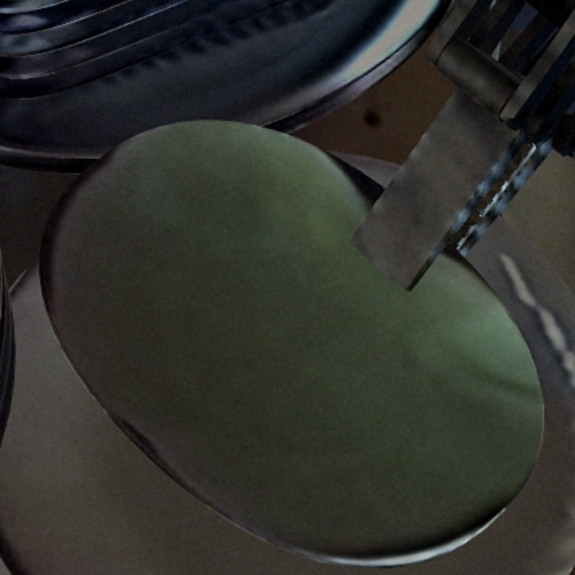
Measured in 3D, the distance from the surface at [512, 370] to the surface at [495, 180] is 5.4 cm.
In camera coordinates, the surface at [491, 448] has a depth of 55.6 cm.
The green plate located at [245, 315] sits 59.0 cm from the camera.
The distance between the lens and the surface at [512, 370] is 56.6 cm.
From the lens, the surface at [442, 378] is about 57.7 cm away.
The actual distance between the surface at [16, 489] and the green plate located at [245, 315] is close to 8.9 cm.
The surface at [16, 489] appears at a camera distance of 60.5 cm.
The Euclidean distance from the surface at [529, 427] to the surface at [491, 448] measures 1.2 cm.
